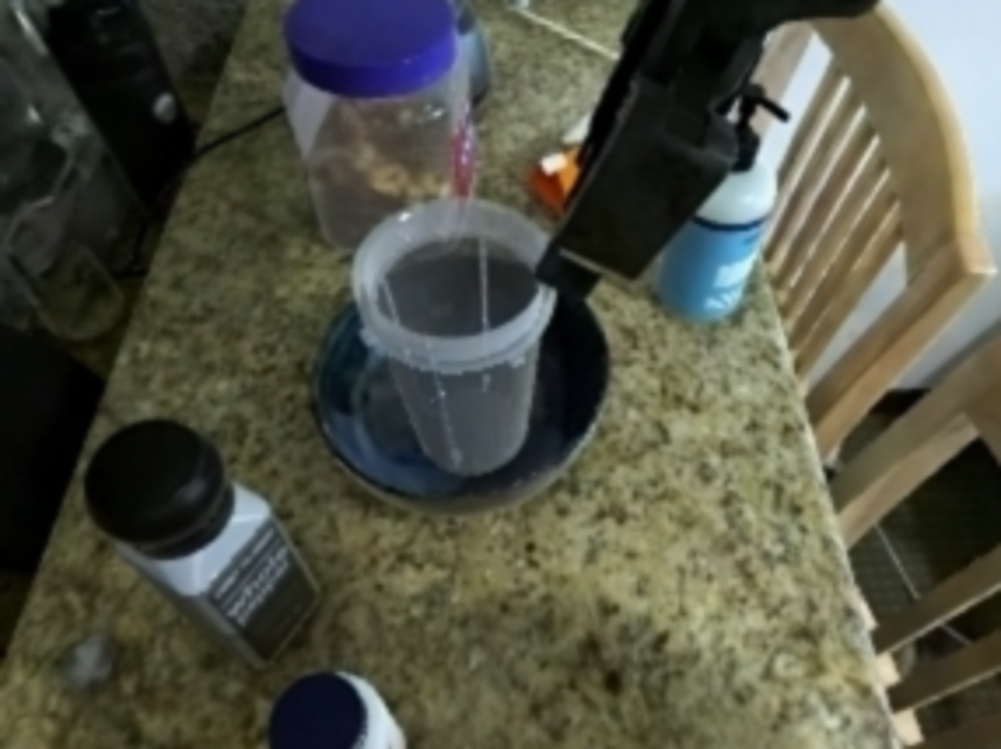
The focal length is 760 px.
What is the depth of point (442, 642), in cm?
43.5
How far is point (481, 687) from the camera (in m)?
0.422
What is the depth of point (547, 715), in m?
0.414
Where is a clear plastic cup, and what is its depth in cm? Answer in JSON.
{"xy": [470, 330], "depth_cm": 49.3}
